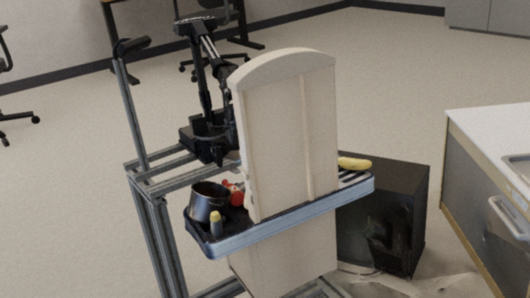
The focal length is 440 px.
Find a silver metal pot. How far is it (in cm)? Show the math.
Position in the image: (203, 212)
Edges: (189, 198), (227, 206)
Span in the image = √((227 - 189)² + (206 - 198)²) = 39 px
Actual span ≈ 8.8 cm
Depth = focal length × actual span / span in the image = 440 × 8.8 / 39 = 99.3 cm
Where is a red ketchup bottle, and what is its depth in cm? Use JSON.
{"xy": [234, 197], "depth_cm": 102.9}
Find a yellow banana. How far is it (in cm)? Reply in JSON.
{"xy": [352, 163], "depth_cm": 112.2}
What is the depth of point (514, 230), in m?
1.17
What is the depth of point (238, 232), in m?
0.96
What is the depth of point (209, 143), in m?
1.23
